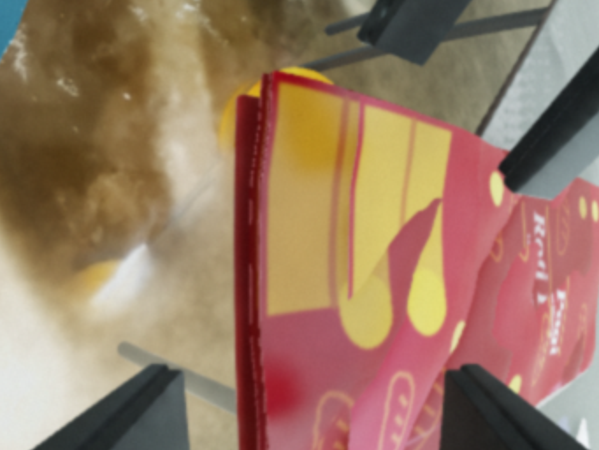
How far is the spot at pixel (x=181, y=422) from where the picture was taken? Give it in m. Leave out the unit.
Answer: 0.087
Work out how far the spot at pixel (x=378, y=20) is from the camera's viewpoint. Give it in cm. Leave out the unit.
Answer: 12.5
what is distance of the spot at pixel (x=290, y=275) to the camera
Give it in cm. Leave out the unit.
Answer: 10.6
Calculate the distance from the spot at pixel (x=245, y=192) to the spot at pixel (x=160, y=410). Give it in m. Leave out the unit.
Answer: 0.051
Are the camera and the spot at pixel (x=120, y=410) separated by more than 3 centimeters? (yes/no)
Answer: yes
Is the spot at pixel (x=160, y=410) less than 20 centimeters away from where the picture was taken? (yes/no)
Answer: yes
